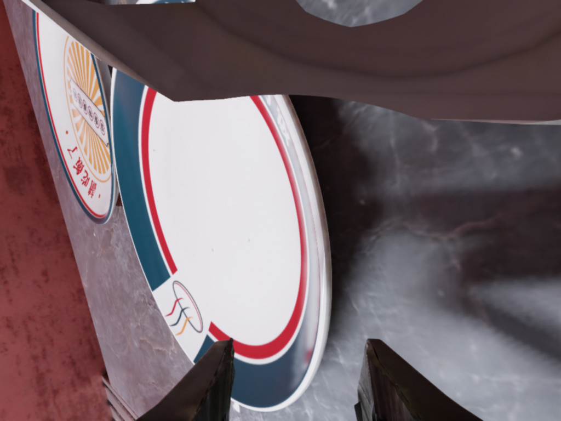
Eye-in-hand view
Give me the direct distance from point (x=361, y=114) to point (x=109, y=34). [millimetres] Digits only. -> 108
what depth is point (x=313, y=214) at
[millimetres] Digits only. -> 115
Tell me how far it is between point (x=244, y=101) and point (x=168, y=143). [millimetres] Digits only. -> 79
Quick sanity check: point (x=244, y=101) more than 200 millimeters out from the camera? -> No
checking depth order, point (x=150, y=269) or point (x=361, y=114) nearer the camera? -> point (x=361, y=114)
